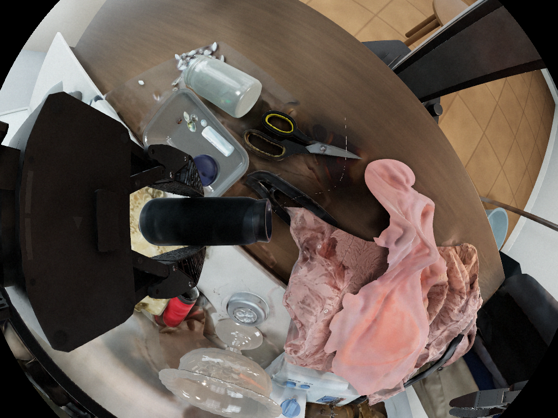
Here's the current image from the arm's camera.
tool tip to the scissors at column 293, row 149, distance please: 0.18 m
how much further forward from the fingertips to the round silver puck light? 0.12 m
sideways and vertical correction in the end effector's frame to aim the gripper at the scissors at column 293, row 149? 0.09 m right / 0.11 m up
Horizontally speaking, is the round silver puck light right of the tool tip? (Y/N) Y
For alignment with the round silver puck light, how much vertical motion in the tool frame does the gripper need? 0.14 m down
